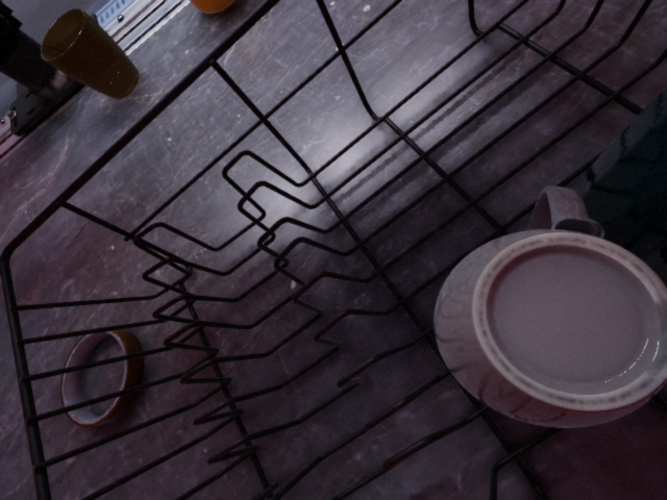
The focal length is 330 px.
At what distance from the camera does pixel <505, 61> appear?
10 in

How far off is the translucent brown cup at <104, 63> from the white cup at <569, 326>?
20 in

Tell me which of the translucent brown cup at <104, 63> and pixel <548, 134> sits nearer to the lens.
pixel <548, 134>

How much farther away does the black dish rack at <394, 461> sit than the white cup at <569, 326>?
2 in

From this vantage point, how far off is pixel <55, 1>?
23 in

Checking: how far is pixel <353, 292> from my camera right now?
10 in

Would you say pixel <341, 315> sits under 5 in away from the camera? Answer yes or no.
no

For this image, is pixel <395, 352> less than 16 in away from the camera? Answer yes or no.
yes

